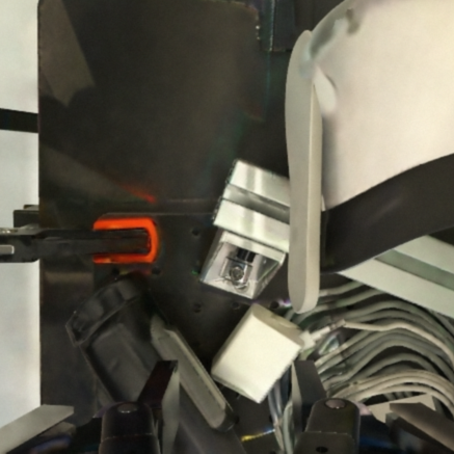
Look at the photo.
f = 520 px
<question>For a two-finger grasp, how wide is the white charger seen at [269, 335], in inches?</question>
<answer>1.6in.</answer>
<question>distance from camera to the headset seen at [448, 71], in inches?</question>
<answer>7.1in.</answer>
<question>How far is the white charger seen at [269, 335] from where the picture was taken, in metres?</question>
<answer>0.307m.</answer>
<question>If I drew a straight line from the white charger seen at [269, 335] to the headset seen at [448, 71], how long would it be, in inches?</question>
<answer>7.3in.</answer>
